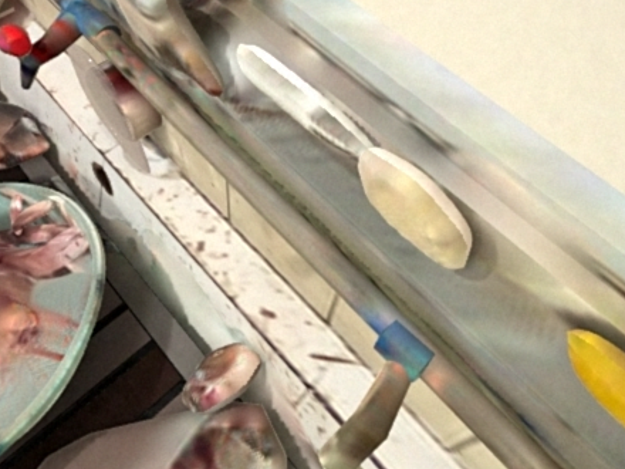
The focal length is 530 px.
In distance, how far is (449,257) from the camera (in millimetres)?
390

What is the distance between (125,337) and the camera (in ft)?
3.230

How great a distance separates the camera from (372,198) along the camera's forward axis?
0.407m

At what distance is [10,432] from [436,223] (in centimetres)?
65.7

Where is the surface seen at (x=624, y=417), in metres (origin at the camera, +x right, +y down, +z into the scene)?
(0.193, 0.108, 0.347)

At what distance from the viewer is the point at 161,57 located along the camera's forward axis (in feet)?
1.634

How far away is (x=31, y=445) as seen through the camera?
3.004 ft

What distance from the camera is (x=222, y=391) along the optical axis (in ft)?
2.848

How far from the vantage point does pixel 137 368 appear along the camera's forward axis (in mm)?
963

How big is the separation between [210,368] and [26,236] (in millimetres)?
397

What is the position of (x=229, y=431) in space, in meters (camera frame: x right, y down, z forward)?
(-0.126, 0.291, 0.873)

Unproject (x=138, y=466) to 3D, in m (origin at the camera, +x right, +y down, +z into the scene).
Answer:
(-0.253, 0.328, 0.840)

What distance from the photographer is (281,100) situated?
450 millimetres

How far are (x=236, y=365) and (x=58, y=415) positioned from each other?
0.308 m

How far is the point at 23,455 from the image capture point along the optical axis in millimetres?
909
